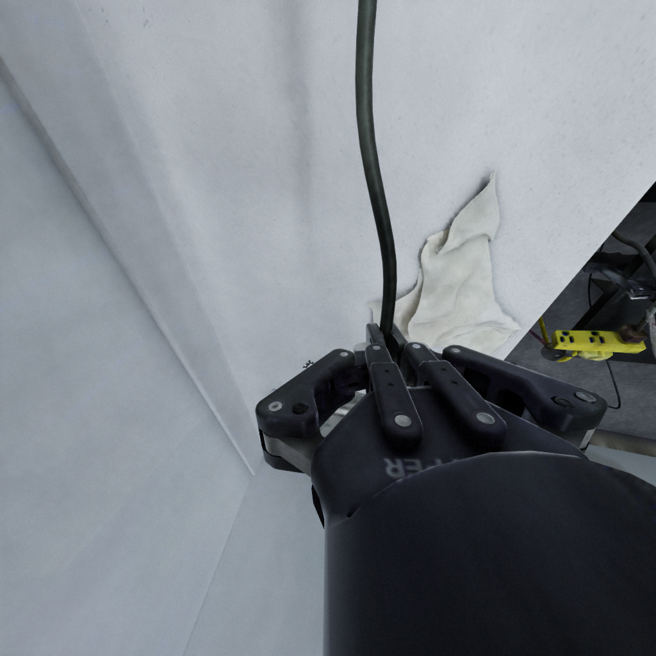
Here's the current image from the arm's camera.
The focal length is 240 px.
| the black cable at column 389, row 252 observed depth (mm) | 135 |
| pixel column 545, row 56 camera depth (mm) | 210 |
| pixel column 401, row 275 z-depth (mm) | 378 |
